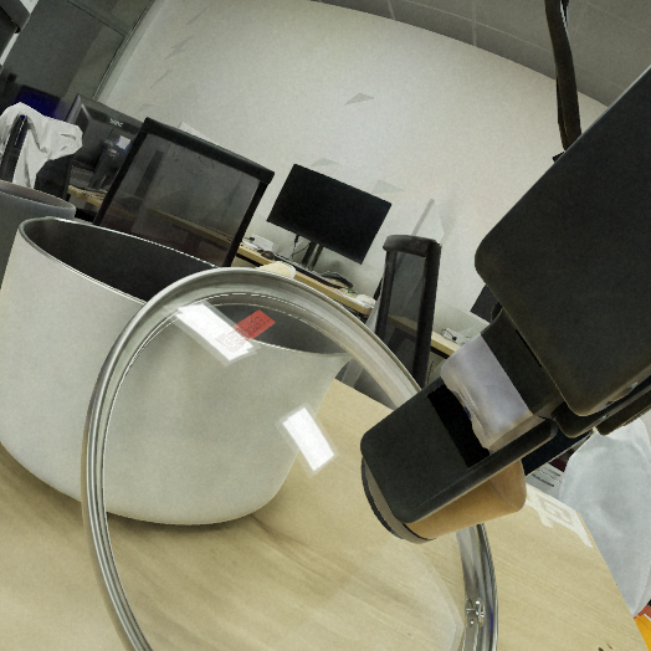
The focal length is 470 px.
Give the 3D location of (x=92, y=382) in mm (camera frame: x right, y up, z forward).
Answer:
(-73, -15, 136)

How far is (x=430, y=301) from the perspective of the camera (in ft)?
3.537

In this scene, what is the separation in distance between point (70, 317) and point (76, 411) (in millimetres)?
30

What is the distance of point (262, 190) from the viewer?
5.073ft

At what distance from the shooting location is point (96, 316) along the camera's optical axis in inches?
5.26

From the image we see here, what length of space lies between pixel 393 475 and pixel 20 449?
13.7 centimetres

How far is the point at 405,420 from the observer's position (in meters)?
0.090

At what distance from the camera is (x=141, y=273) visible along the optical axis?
27.7cm

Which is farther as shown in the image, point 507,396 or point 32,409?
point 32,409

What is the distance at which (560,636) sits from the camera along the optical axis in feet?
0.602

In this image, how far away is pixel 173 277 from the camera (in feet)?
0.942

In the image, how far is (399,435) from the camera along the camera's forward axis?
91 millimetres

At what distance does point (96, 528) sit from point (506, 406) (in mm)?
72

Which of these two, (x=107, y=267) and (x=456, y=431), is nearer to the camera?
(x=456, y=431)

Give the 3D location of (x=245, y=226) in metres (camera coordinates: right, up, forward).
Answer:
(-0.278, 0.346, 1.614)

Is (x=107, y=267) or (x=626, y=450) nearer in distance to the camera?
(x=107, y=267)

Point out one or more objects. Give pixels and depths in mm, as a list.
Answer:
- clear glass lid (227,635): 72 mm

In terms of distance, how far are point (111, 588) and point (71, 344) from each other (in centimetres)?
9.0
